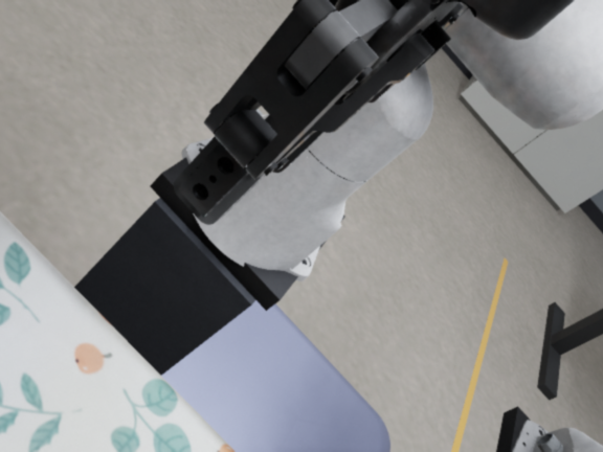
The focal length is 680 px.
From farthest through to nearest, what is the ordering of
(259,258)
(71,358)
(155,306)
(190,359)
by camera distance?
1. (190,359)
2. (155,306)
3. (259,258)
4. (71,358)

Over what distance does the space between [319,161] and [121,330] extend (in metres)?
0.325

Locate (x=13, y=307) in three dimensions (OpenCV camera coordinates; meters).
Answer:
(-0.213, 0.060, 0.502)

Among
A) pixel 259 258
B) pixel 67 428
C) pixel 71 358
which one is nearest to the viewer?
pixel 67 428

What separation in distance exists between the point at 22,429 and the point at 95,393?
6.1 cm

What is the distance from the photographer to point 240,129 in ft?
0.685

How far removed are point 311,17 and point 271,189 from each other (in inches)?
17.69

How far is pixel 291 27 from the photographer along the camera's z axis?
18.0 cm

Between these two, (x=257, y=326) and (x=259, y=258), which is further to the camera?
(x=257, y=326)

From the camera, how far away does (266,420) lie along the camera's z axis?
112.2cm

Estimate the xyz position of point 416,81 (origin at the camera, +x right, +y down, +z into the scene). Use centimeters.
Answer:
(9.6, -12.2, 56.8)

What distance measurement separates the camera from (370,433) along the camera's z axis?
1.270 metres

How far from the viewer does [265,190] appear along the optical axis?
62.7 cm

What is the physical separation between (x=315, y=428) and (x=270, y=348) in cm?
16.0

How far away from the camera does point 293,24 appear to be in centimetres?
17.9

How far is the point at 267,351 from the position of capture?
121.2 cm

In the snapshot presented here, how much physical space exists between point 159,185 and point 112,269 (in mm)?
123

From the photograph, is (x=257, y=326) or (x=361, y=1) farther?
(x=257, y=326)

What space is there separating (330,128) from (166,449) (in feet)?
1.239

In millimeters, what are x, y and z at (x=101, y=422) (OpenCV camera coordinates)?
(-147, 144, 497)

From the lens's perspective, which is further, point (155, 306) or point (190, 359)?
point (190, 359)

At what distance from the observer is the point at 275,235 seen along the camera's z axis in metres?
0.653

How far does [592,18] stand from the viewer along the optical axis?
0.483 metres
